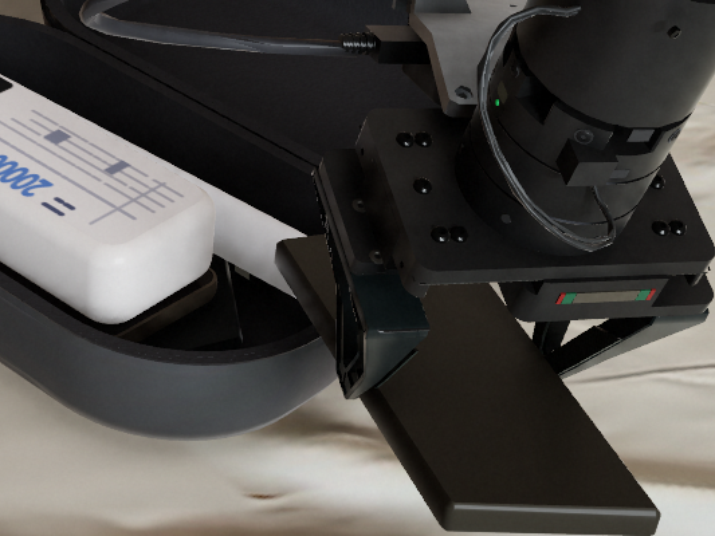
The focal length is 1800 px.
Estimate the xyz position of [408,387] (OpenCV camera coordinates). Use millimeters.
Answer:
(17, 40, 603)

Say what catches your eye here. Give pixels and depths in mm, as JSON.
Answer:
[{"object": "white rounded block", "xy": [57, 229], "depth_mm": 707}]

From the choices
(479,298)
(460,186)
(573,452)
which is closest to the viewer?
(460,186)

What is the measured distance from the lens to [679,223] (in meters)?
0.562

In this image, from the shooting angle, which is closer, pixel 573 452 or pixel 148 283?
pixel 573 452

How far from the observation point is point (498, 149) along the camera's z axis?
0.485 metres

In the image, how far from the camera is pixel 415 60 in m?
0.604

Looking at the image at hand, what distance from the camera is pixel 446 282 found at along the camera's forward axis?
0.529 metres

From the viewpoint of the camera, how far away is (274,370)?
68.9 cm

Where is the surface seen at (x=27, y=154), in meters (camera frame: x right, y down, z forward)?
(-0.136, -0.047, 0.741)

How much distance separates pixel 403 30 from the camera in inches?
24.01

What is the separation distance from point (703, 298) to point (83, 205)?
26.3 cm

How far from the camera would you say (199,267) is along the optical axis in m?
0.740

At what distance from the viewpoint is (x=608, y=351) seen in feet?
1.980

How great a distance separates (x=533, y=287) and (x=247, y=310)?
25.5 cm

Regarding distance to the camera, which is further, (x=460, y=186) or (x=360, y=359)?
(x=360, y=359)

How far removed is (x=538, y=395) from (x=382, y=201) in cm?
10.7

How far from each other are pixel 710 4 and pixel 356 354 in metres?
0.197
